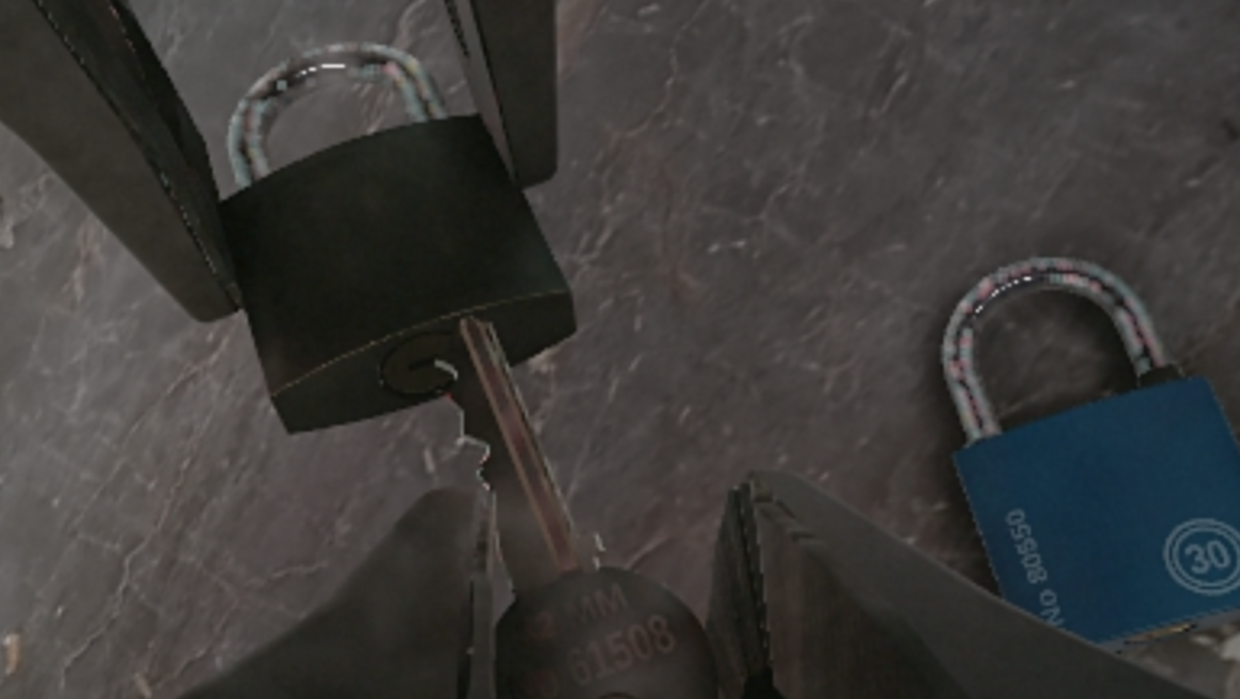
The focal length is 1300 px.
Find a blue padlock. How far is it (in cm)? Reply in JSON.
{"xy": [1170, 552], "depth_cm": 18.2}
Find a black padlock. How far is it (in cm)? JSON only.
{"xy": [333, 285], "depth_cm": 13.1}
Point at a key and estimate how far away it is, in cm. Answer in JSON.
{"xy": [555, 636], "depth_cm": 9.3}
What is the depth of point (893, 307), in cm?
22.6
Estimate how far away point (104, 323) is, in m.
0.310
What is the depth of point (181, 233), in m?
0.124
